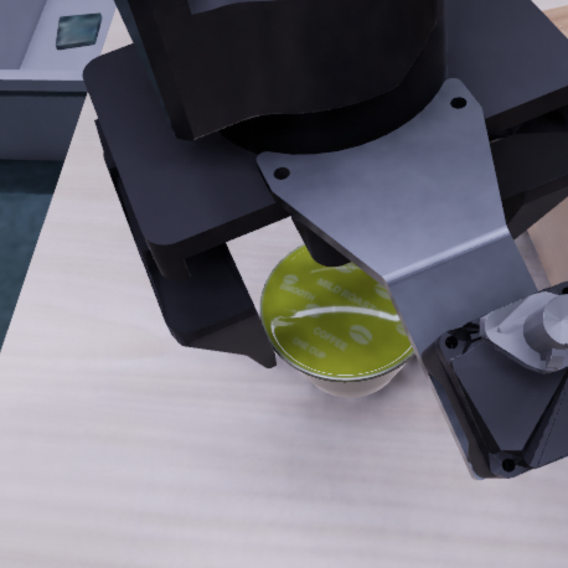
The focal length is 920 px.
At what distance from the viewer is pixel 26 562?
28.2cm

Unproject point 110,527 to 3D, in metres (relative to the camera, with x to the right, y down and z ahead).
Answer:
(-0.054, 0.076, 0.285)

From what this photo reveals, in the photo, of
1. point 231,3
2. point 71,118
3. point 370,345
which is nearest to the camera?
point 231,3

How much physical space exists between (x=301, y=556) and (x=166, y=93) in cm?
16.2

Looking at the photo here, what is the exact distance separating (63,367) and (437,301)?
186mm

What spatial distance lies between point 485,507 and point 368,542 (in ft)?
0.120

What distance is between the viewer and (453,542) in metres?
0.271

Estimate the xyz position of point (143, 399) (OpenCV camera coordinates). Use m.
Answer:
(-0.048, 0.039, 0.309)

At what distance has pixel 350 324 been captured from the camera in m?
0.271

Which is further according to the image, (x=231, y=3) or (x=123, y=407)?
(x=123, y=407)

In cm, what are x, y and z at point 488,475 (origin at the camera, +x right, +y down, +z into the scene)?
(3.4, 3.2, 15.2)

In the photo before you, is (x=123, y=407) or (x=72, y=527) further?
(x=123, y=407)

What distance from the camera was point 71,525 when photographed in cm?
28.7

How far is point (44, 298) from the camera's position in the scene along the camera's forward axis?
33.7 cm

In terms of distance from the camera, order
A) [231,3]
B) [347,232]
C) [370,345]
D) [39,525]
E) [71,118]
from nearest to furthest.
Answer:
[231,3] → [347,232] → [370,345] → [39,525] → [71,118]

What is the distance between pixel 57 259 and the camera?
1.134ft

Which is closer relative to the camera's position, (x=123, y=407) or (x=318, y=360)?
(x=318, y=360)

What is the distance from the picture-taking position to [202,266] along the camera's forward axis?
0.217 metres

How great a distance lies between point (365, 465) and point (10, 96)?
3.080 ft

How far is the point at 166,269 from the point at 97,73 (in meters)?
0.058

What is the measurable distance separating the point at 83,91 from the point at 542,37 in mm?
923

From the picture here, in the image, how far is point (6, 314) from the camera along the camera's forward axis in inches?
43.22

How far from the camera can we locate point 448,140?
0.608ft
